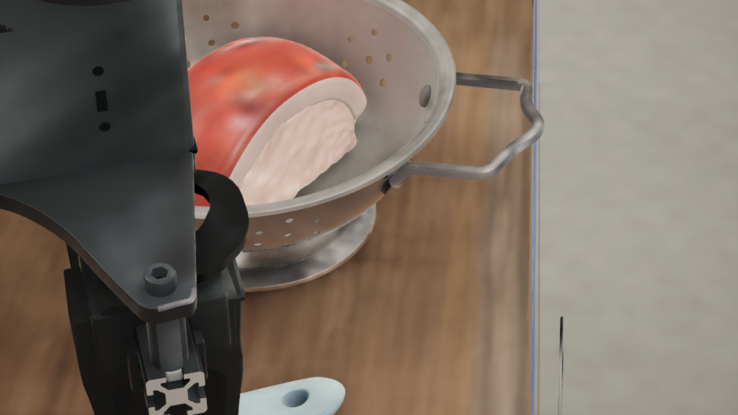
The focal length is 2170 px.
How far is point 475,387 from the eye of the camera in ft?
1.522

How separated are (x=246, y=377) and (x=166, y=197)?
0.107 metres

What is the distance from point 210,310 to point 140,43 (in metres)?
0.048

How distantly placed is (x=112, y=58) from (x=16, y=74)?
0.053 feet

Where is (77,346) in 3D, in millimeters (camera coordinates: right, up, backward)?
(-50, -24, -375)

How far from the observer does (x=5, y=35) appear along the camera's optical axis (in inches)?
13.88

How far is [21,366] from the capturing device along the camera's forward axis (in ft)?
1.565

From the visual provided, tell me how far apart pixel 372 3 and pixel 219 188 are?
144 mm

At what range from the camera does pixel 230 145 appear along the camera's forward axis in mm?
475

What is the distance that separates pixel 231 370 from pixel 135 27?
0.223 ft

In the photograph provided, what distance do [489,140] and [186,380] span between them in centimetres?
18.7

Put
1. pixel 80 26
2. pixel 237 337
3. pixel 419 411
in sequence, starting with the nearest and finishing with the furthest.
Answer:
pixel 80 26 → pixel 237 337 → pixel 419 411

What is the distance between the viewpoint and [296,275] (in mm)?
495

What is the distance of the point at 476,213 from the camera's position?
513mm

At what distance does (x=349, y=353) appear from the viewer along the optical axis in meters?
0.475

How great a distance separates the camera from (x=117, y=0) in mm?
346

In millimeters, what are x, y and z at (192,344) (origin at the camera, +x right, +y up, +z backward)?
(-30, -23, -369)

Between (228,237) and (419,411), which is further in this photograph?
(419,411)

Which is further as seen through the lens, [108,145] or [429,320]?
[429,320]

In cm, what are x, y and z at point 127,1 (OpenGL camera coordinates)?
(-3.8, 3.3, -34.7)

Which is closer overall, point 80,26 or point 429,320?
point 80,26

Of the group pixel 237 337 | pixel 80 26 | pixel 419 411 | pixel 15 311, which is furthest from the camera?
pixel 15 311

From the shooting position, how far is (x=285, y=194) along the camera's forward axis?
0.493 metres
